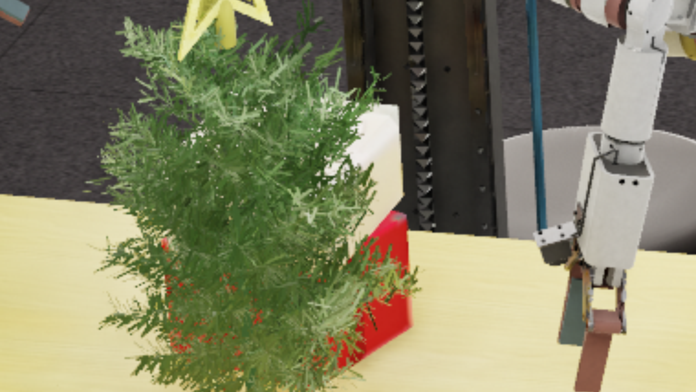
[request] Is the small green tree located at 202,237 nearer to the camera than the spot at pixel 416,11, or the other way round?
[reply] small green tree located at 202,237
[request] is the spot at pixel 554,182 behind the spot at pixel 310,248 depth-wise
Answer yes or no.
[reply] Yes
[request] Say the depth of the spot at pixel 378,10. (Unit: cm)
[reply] 523
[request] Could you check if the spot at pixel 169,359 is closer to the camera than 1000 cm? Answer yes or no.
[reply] Yes
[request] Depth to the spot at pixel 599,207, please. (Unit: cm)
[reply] 439
